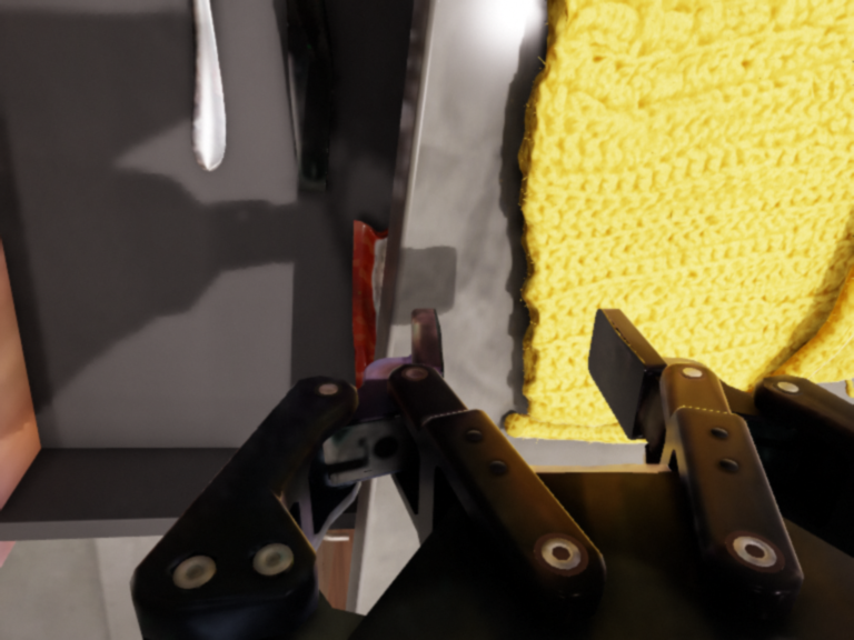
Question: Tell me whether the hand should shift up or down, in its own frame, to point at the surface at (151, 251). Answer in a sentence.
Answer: For pointing at the surface at (151, 251), the required vertical shift in the end effector's frame is down.

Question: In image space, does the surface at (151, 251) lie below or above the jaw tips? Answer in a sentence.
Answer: The surface at (151, 251) appears above the jaw tips in the picture.

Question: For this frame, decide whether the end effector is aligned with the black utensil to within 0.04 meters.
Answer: No.

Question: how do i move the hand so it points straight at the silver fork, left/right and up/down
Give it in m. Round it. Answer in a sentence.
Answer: For the TCP to aim directly at the silver fork, the required in-plane correction is 0.14 meters to the left and 0.03 meters up.

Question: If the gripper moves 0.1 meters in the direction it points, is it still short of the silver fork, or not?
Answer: Yes.

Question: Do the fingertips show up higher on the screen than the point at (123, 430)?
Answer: Yes.

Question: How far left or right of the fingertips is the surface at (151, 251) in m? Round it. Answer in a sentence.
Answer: The horizontal offset in the image from the tool tip to the surface at (151, 251) is 0.19 meters to the left.

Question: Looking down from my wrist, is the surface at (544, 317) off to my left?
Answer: No.

